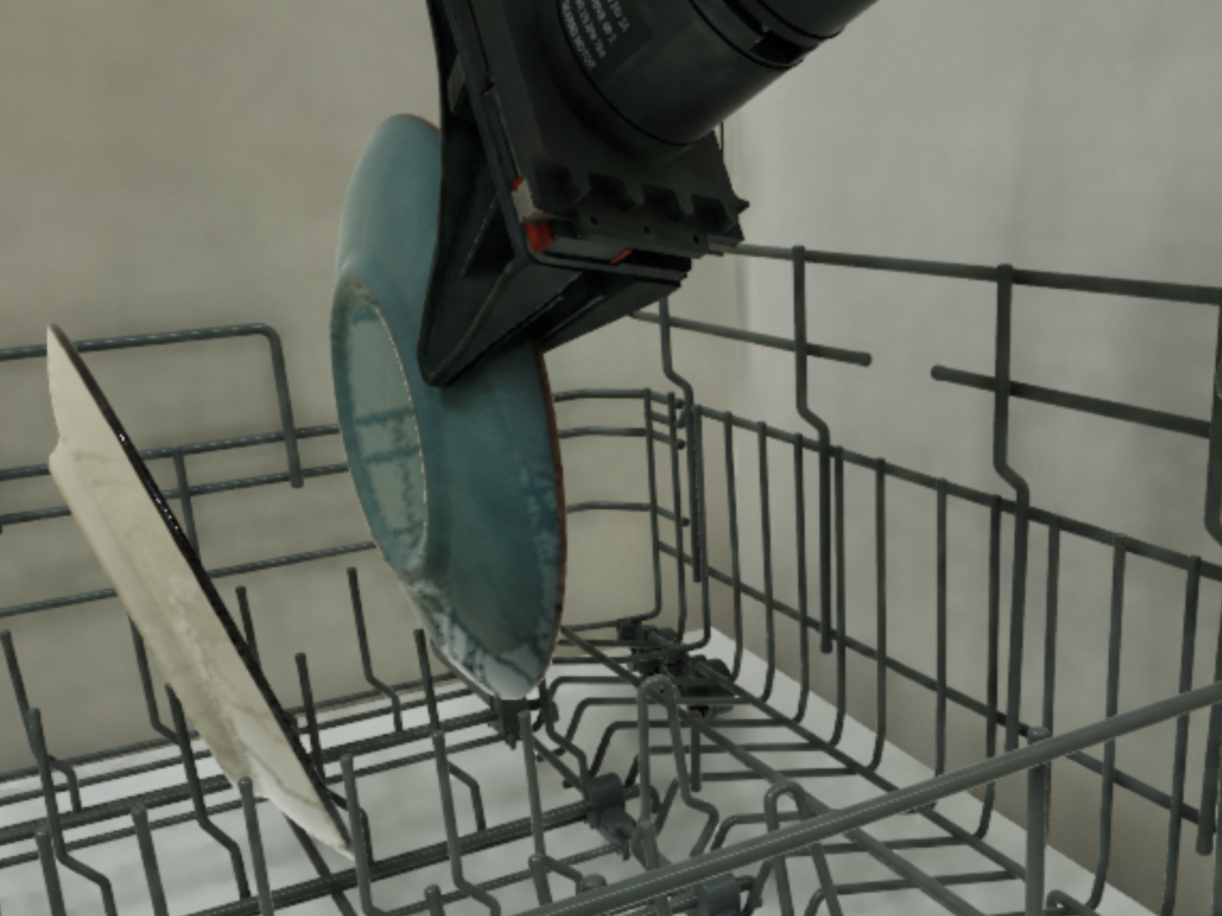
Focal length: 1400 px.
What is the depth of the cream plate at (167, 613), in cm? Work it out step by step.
Physical span ≈ 16.5 cm
Edges: (49, 385), (301, 827)
Span in the image = √((301 - 49)² + (827 - 385)²) = 509 px
Distance = focal length · physical span / span in the image = 1400 · 16.5 / 509 = 45.4 cm
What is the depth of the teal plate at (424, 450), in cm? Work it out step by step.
Physical span ≈ 20.6 cm
Edges: (386, 117), (503, 699)
Span in the image = √((503 - 386)² + (699 - 117)²) = 594 px
Distance = focal length · physical span / span in the image = 1400 · 20.6 / 594 = 48.6 cm
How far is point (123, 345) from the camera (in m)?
0.61
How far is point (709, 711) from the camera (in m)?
0.70
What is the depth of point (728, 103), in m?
0.37
